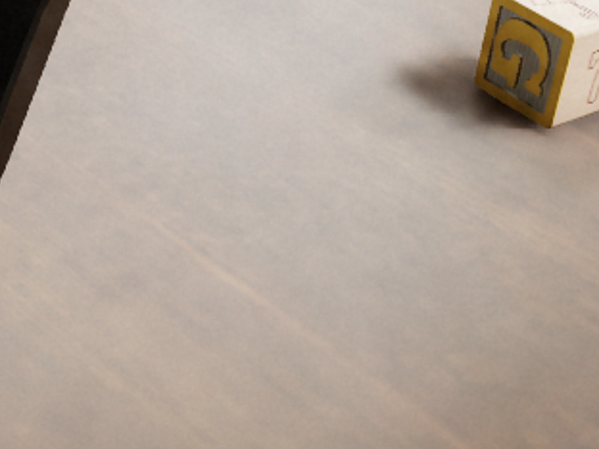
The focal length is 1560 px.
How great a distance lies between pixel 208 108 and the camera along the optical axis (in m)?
0.422

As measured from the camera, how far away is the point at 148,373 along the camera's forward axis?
1.065 ft

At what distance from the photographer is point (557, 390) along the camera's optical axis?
339 mm

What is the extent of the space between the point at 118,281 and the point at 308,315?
0.044 m

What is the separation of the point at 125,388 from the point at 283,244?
0.068 meters

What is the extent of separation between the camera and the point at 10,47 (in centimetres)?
15.8

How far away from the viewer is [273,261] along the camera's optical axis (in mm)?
365

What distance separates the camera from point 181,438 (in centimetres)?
30.9

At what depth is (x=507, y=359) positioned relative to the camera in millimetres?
346

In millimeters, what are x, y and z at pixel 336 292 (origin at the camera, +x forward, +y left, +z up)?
(358, -9, -16)

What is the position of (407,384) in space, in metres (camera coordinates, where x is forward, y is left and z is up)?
(0.334, -0.023, -0.034)

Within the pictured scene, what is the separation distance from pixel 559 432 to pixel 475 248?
2.62 inches

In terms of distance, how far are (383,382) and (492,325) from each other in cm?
3.6

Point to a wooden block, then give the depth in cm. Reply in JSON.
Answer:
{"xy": [546, 22], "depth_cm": 42.4}

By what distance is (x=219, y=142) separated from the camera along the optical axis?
40.7 centimetres

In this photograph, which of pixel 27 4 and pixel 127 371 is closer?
pixel 27 4
